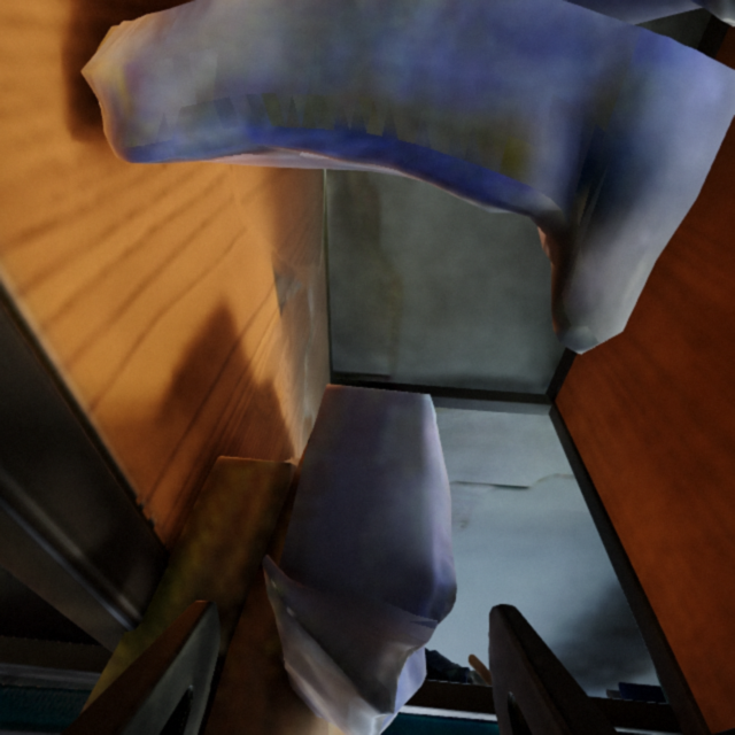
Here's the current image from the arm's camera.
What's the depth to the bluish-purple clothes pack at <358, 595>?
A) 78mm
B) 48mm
A
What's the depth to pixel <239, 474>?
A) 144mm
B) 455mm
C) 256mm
A
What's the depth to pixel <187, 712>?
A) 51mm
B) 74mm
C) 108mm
B
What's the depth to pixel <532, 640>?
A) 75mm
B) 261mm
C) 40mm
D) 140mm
A
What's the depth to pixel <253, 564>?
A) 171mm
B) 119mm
B
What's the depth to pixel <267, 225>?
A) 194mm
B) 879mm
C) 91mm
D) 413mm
A
